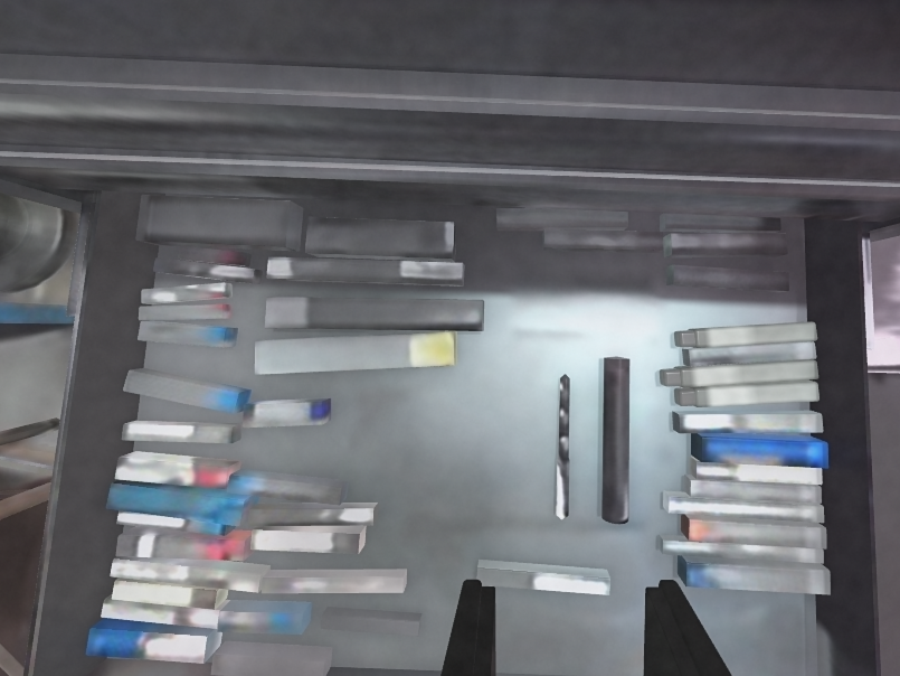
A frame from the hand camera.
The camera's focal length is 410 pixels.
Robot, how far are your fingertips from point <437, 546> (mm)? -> roughly 284 mm
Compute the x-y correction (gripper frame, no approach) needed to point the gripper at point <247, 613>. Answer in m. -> Move the gripper 0.212 m left and 0.185 m down.
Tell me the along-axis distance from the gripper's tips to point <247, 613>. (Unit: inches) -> 8.2 in or so.
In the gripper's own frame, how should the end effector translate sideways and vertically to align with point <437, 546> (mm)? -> Shift 73 mm left and 149 mm down.
